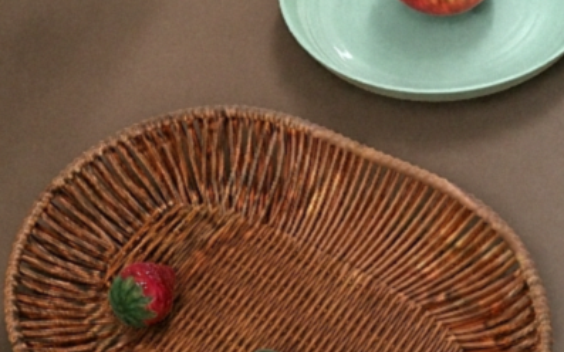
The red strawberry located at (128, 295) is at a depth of 0.537 m.
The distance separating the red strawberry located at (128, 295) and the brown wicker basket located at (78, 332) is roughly 0.042 m.
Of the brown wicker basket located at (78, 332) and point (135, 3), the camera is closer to the brown wicker basket located at (78, 332).
